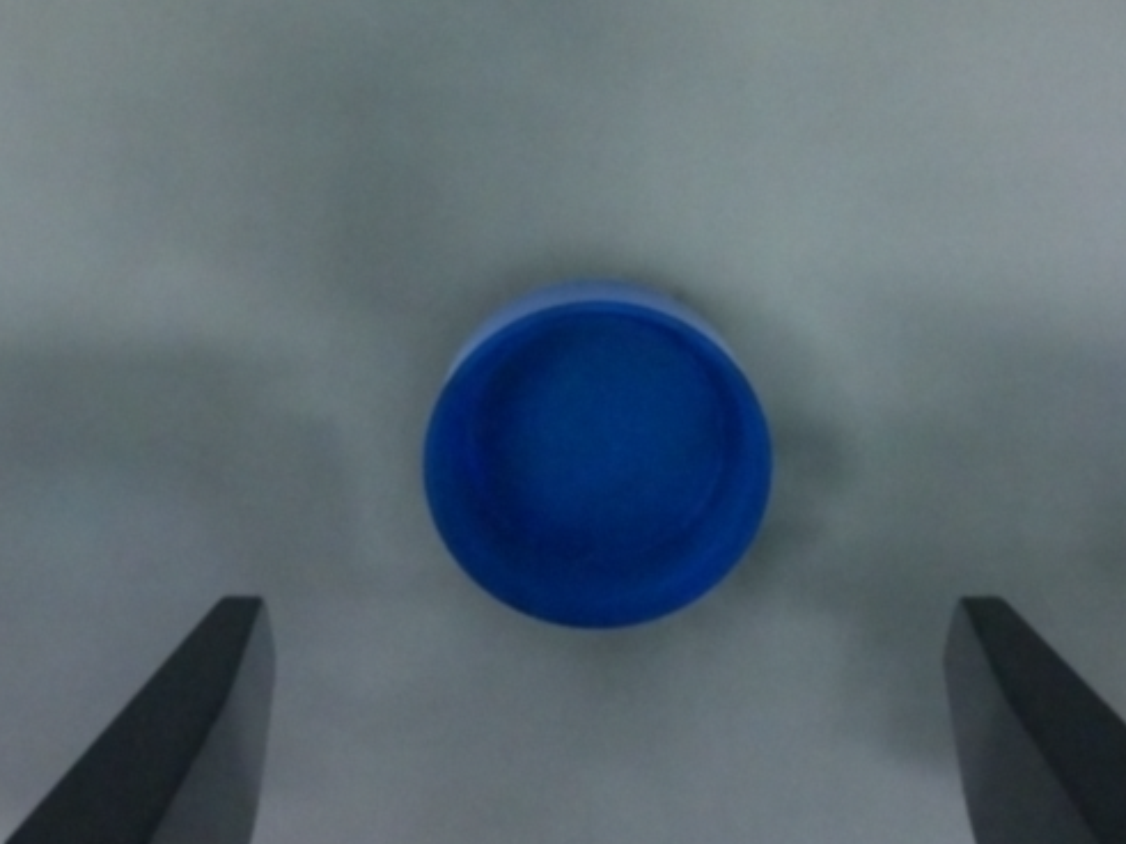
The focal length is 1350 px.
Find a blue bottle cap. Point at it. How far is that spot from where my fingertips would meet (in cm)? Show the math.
Where the fingertips would meet: pixel (610, 630), depth ≈ 13.5 cm
Blue bottle cap: pixel (654, 494), depth ≈ 16.7 cm
Ahead = object depth - fingertip depth = 16.7 - 13.5 = 3.2 cm
Right of the fingertips ≈ 0.6 cm
Down from the fingertips ≈ -1.0 cm
Straight-line distance = sqrt(ahead^2 + right^2 + down^2) = sqrt(3.2^2 + 0.6^2 + (-1.0)^2) = 3.4 cm
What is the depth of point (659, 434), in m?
0.165
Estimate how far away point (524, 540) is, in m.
0.166
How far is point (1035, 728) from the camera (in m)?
0.113
